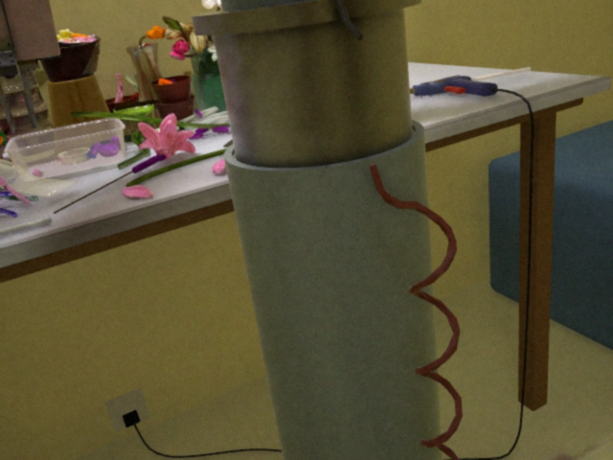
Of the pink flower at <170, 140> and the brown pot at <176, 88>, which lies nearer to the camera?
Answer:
the pink flower
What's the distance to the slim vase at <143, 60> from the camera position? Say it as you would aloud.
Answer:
one hundred five centimetres
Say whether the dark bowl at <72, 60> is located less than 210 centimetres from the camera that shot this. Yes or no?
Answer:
yes
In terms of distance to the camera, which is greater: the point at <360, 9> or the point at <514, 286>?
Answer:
the point at <514, 286>
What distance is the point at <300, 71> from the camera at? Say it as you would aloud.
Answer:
forty-two centimetres
